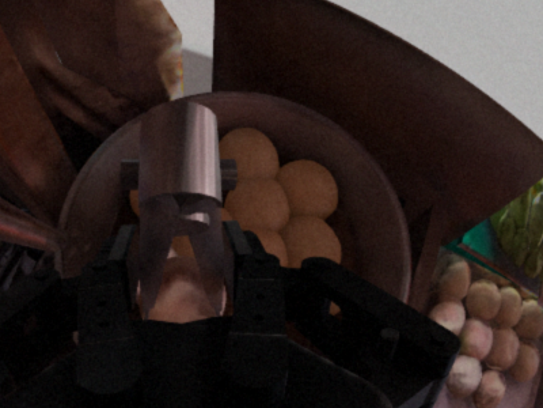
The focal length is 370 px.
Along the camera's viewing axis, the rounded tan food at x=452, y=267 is 55.5 cm out.
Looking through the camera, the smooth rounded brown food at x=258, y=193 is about 40.8 cm away.
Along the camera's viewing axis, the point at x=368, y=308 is 9.4 cm out.
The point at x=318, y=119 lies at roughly 43.7 cm from the camera.
